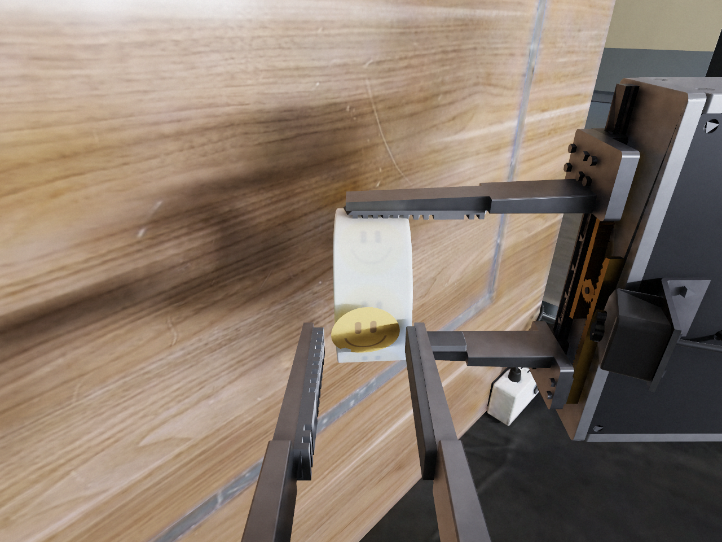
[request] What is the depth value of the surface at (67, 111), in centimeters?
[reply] 20.5 centimeters
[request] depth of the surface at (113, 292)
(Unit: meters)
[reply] 0.249 meters
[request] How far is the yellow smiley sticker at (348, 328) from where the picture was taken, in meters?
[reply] 0.162 meters
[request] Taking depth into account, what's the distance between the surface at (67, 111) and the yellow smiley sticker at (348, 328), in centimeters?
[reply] 16.6 centimeters
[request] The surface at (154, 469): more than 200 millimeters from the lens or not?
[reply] yes
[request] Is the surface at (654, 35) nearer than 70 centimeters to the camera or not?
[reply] no
